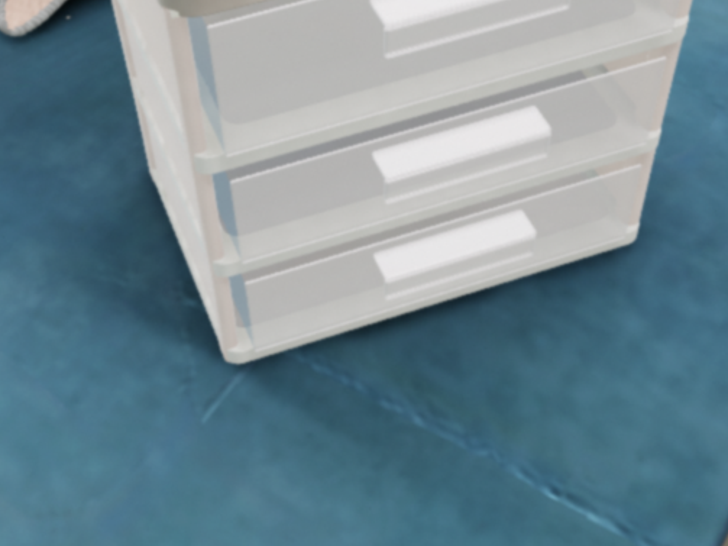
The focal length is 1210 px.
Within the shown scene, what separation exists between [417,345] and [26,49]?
1.008 ft

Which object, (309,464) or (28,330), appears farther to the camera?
(28,330)

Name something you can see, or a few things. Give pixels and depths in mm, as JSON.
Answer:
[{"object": "white drawer organizer", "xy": [487, 89], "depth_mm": 472}]

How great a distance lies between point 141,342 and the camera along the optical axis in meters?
0.560

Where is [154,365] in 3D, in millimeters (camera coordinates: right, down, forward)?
(-96, 42, 551)

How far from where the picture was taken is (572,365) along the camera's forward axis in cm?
54.6

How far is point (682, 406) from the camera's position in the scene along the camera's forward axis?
531mm

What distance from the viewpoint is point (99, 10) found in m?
0.718

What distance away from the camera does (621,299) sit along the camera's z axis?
0.569 meters

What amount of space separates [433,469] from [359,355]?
68 mm

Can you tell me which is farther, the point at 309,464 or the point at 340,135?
the point at 309,464

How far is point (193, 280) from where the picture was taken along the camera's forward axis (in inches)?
22.97

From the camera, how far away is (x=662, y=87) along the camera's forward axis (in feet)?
1.689

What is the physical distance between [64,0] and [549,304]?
1.121 ft

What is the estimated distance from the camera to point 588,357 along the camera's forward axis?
54.9 cm

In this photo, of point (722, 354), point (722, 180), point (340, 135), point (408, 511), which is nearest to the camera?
point (340, 135)

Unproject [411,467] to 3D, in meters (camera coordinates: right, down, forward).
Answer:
(0.020, 0.082, 0.514)

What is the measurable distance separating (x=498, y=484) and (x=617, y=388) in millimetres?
73
